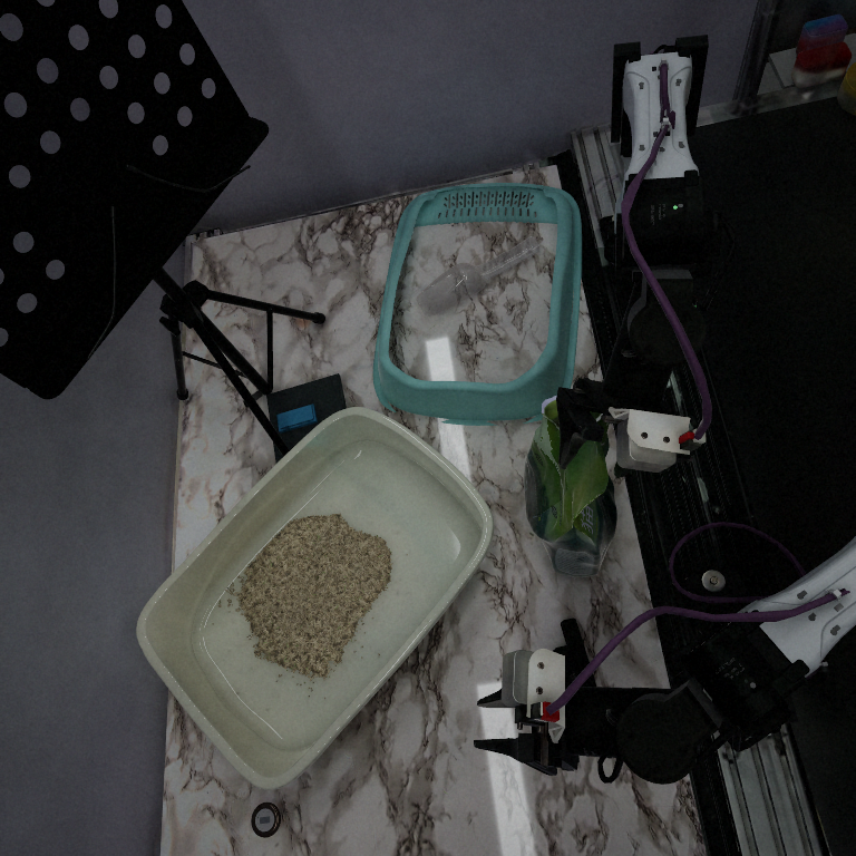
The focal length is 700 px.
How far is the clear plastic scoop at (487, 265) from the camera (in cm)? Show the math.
Actual span ≈ 22.5 cm
Opposite edges: (420, 306), (533, 238)
Span in the image = √((533 - 420)² + (306 - 238)²) = 132 px
Depth = focal length × actual span / span in the image = 700 × 22.5 / 132 = 119.3 cm
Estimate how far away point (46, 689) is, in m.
0.809
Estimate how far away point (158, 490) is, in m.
1.122
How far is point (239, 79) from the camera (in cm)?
110.5
